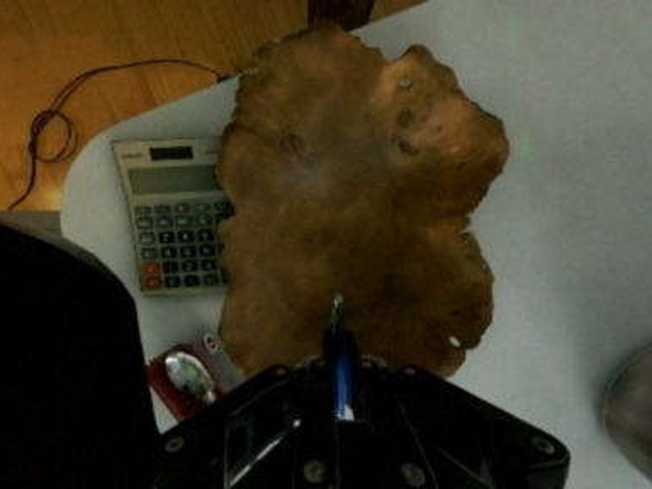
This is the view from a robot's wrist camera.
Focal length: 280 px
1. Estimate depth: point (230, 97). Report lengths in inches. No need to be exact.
10
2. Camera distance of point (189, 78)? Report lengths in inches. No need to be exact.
36
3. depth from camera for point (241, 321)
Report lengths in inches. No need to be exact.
9
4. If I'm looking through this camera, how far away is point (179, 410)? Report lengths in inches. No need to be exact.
10
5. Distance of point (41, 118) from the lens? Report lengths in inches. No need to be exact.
35
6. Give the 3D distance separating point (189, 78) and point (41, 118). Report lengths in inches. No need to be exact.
20
